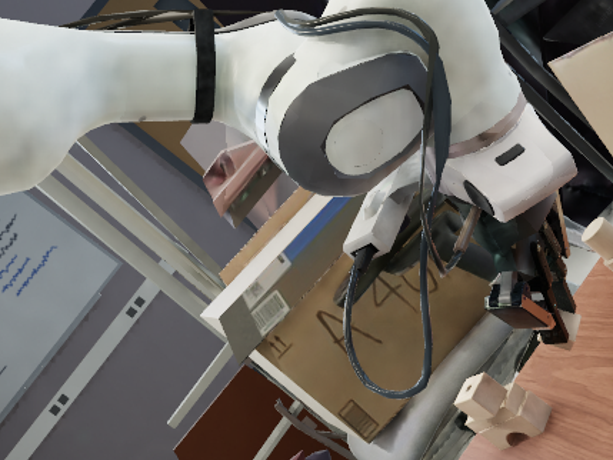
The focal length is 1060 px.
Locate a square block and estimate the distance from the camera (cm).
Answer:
(480, 406), 91.0 cm

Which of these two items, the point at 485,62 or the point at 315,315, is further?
the point at 315,315

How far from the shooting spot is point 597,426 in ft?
2.760

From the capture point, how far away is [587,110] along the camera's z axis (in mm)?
1102

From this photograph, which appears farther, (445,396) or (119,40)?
(445,396)

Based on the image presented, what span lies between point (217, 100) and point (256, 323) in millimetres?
1009

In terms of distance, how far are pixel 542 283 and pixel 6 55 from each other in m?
0.435

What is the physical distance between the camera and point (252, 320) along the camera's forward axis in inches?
69.14

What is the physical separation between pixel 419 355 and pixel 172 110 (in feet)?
3.813

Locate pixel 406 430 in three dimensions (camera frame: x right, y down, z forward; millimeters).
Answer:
(171, 344, 1797)

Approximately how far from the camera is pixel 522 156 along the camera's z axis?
2.339 feet

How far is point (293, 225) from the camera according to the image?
2.017 metres

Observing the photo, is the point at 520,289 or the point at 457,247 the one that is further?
the point at 520,289

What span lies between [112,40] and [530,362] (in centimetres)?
54.6

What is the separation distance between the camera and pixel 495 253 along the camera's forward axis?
2.604 feet

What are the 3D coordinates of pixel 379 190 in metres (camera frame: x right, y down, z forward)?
(0.055, -0.030, 0.804)

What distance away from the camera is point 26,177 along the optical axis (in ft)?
2.068

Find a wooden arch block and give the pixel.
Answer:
[527,415]

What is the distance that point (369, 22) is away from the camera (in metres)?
0.653
